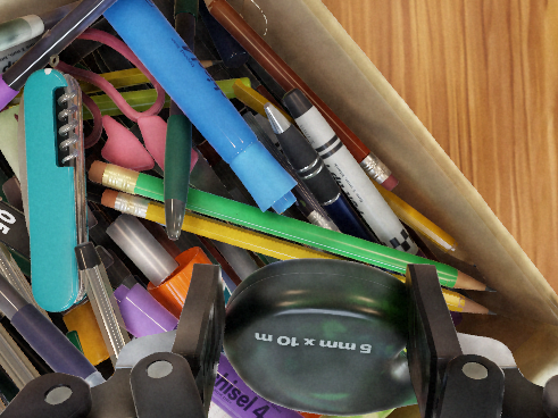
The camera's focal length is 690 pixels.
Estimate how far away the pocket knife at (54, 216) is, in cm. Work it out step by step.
Actual span ≈ 9.1 cm
Endpoints: (47, 68), (59, 311)
Span in pixels = √((59 − 47)² + (311 − 68)²) = 243 px
Depth = focal length × actual span / span in pixels = 690 × 9.1 / 243 = 25.8 cm
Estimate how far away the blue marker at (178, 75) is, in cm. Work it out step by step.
Actual span ≈ 1.8 cm
Endpoints: (163, 89), (198, 60)
Span in pixels = √((198 − 163)² + (89 − 60)²) = 45 px
Depth = focal length × actual span / span in pixels = 690 × 1.8 / 45 = 27.6 cm
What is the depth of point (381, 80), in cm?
24.3
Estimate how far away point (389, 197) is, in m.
0.291
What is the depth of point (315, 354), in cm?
18.1
